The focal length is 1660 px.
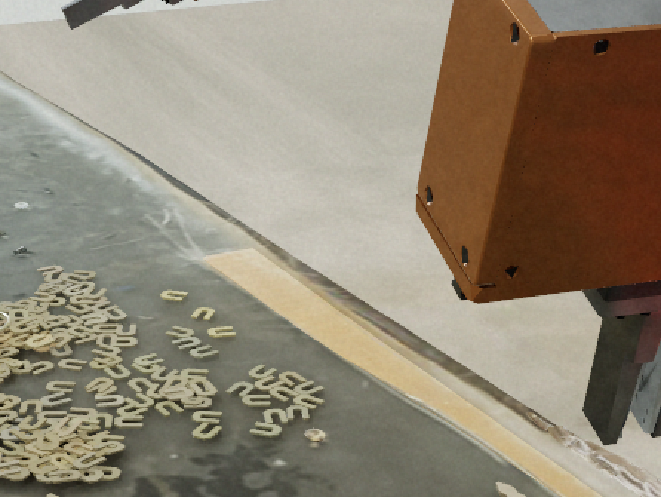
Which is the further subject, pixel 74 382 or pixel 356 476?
pixel 74 382

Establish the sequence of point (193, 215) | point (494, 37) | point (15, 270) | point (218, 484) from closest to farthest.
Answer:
point (494, 37), point (218, 484), point (15, 270), point (193, 215)

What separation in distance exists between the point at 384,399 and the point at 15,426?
155 millimetres

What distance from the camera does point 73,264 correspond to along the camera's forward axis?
83.1 centimetres

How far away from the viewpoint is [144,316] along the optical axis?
30.52 inches

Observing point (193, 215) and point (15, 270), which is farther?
point (193, 215)

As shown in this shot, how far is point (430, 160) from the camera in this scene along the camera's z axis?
457 mm

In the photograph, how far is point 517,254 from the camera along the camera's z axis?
43.5 centimetres

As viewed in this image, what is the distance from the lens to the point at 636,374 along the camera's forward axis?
0.505 meters

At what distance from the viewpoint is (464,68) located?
429 millimetres

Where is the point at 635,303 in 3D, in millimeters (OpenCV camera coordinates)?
(85, 15, 467)

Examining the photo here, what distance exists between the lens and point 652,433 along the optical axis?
20.77 inches

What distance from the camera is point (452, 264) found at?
450 mm

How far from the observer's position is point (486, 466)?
653 millimetres

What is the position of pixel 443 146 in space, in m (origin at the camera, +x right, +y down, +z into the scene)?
(0.030, -0.027, 0.447)

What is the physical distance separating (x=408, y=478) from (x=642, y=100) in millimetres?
265

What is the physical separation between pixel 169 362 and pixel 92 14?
0.462 m

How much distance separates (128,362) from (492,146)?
0.347 metres

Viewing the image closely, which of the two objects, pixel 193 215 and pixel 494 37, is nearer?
pixel 494 37

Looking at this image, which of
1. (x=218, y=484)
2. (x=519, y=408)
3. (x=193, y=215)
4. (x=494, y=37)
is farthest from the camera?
(x=193, y=215)

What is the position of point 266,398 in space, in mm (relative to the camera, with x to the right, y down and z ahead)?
(-27, 63, 699)

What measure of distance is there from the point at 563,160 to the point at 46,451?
30.2 centimetres

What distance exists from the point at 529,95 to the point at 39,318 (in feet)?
1.345
